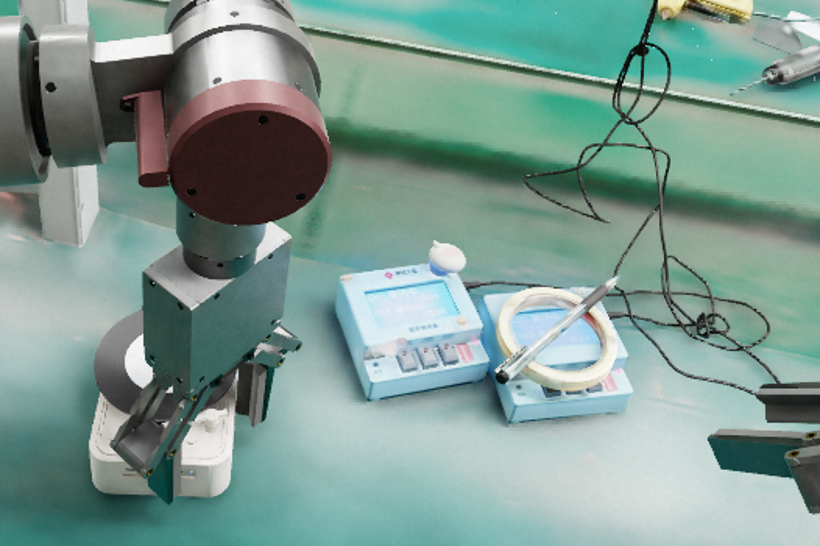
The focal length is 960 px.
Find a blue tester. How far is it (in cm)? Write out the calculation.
Pixel: (429, 334)
Opposite edges: (346, 340), (478, 316)
Size in pixels = √((478 − 346)² + (340 − 316)²) = 134 px
Actual size ≈ 10.9 cm
Depth = focal length × actual size ÷ size in pixels = 960 × 10.9 ÷ 134 = 78.1 cm
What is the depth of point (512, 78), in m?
1.167
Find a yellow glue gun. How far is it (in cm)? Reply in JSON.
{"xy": [724, 5], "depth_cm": 132.0}
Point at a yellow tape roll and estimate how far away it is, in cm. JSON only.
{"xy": [597, 326], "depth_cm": 77.1}
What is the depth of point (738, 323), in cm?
89.1
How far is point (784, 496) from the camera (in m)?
0.733
